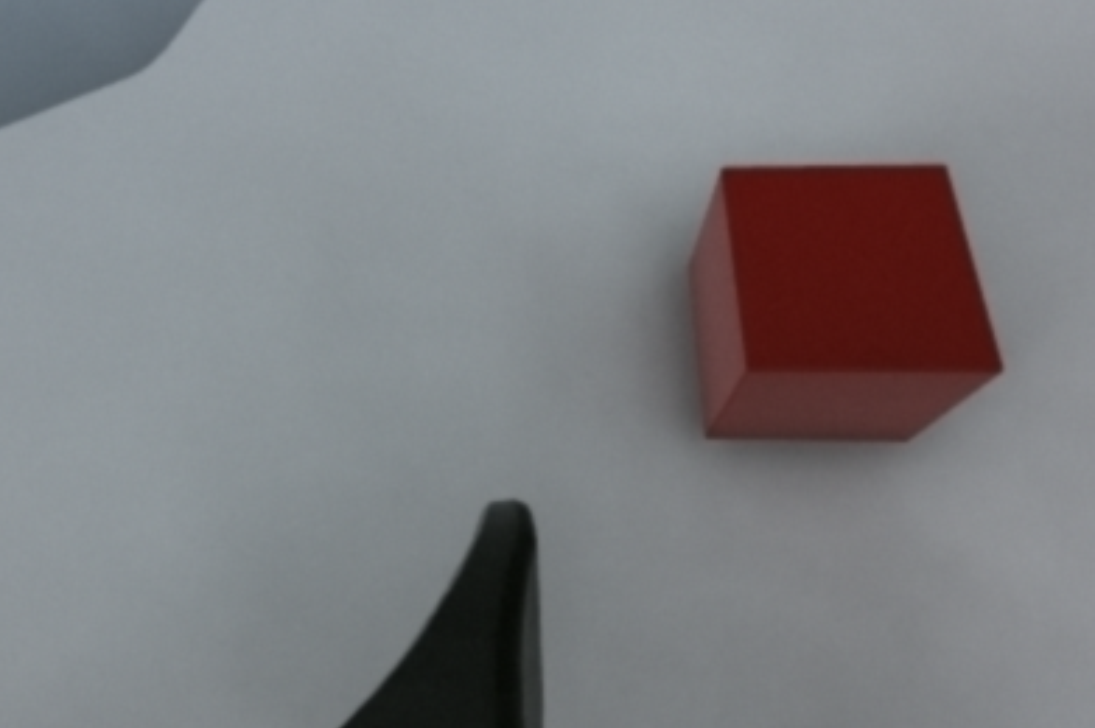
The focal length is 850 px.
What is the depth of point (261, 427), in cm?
21.2
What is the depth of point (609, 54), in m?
0.260
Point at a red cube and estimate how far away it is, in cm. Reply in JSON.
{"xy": [855, 287], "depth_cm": 16.7}
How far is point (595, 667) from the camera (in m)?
0.181
